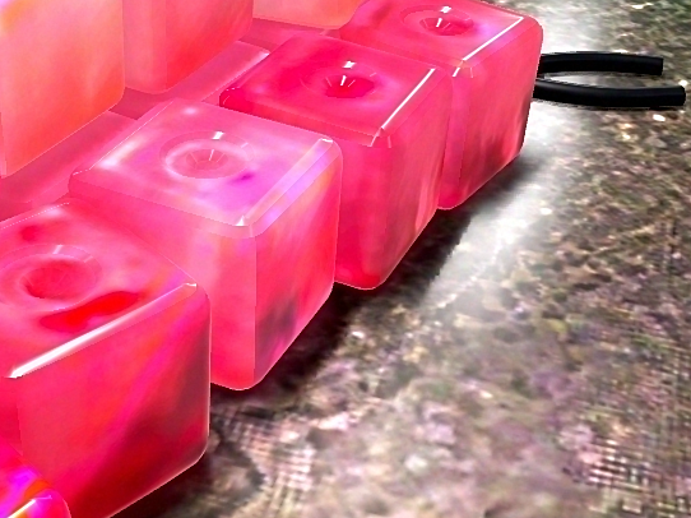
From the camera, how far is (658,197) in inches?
16.04

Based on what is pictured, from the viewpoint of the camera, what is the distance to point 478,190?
15.86 inches

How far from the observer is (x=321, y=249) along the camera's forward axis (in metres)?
0.321

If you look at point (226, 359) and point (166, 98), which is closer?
point (226, 359)

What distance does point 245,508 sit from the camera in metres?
0.277

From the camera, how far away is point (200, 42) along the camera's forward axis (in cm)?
33.2

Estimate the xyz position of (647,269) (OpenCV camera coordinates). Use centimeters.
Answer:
(9.5, 0.3, 37.0)

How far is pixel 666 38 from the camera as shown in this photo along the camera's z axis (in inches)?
20.49

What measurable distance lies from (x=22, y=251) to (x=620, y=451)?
156 mm

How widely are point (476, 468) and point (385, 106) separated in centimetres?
10.5

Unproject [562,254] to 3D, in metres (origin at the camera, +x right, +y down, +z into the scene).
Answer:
(0.069, -0.001, 0.374)

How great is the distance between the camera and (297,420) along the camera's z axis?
303 millimetres

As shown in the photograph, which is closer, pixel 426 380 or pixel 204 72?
pixel 426 380

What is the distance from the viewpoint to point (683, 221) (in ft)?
1.297

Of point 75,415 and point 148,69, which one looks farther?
point 148,69

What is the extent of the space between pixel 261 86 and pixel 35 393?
0.443 ft

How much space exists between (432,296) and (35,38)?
14.0 cm

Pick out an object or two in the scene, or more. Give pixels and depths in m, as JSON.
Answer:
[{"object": "black snips", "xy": [579, 93], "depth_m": 0.456}]
